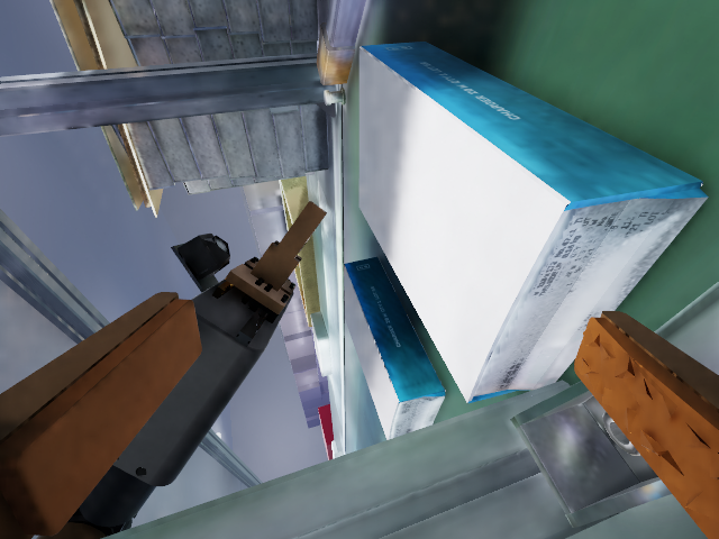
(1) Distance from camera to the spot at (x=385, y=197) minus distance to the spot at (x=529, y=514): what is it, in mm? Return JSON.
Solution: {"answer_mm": 90}
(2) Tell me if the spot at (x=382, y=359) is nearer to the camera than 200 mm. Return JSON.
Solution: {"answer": false}
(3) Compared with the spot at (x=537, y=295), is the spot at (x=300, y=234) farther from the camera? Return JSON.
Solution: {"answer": true}
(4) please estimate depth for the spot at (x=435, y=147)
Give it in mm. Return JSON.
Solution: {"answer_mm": 138}
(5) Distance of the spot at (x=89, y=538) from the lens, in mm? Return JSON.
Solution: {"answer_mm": 228}
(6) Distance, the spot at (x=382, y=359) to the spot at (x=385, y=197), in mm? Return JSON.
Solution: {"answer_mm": 163}
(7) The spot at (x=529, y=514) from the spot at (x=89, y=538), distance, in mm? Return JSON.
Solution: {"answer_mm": 278}
